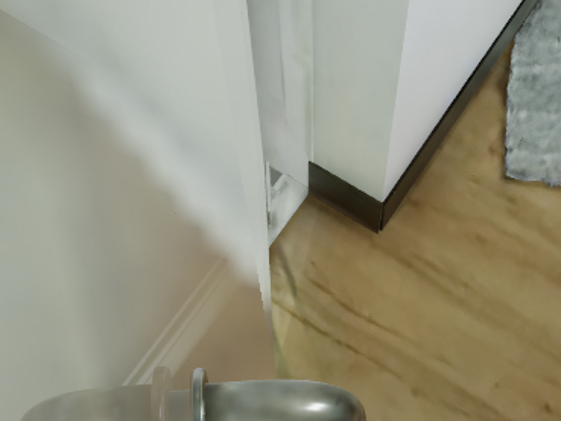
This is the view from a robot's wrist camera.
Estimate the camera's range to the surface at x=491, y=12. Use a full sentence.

Seen from the camera, the surface at x=491, y=12 lies at a depth of 1.51 m.

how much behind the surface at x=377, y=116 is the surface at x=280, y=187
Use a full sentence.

The distance from the camera to the surface at x=280, y=187 minus the distance to the surface at x=377, y=116 comes out to 0.34 m.

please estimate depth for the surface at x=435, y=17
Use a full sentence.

From the viewpoint of this photo, the surface at x=435, y=17 is 1.20 m away.

